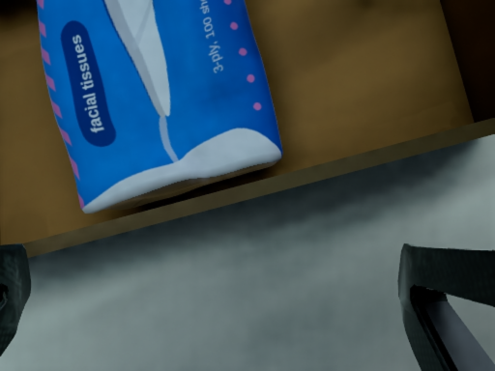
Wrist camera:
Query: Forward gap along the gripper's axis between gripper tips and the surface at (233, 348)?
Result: 8.5 cm.
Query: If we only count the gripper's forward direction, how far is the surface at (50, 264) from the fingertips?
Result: 10.0 cm.
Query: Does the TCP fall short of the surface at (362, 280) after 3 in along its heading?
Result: Yes.
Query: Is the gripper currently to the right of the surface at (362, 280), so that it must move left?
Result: No.
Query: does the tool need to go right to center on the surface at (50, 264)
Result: No.
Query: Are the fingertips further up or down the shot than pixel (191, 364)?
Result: Up.
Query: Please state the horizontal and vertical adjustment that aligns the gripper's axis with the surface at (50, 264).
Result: Left by 10.3 cm / down by 4.6 cm.
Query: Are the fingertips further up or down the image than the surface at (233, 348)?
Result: Up.
